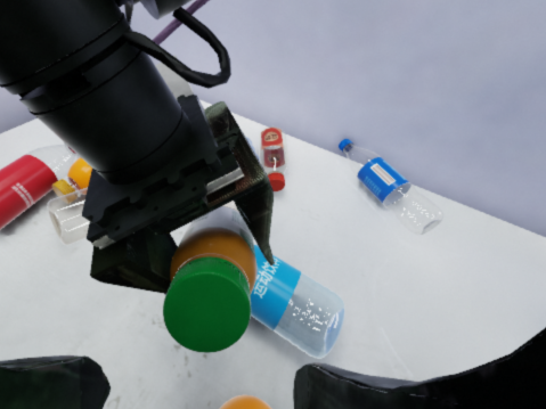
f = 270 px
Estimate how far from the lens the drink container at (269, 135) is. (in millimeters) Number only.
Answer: 527
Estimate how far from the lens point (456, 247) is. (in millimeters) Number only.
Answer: 536
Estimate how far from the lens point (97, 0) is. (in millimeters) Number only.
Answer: 78
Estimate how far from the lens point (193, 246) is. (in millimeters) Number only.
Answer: 151
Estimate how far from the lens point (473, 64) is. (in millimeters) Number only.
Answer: 450
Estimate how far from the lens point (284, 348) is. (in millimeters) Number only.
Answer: 357
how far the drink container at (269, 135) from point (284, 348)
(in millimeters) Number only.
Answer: 357
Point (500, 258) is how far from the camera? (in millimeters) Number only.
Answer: 547
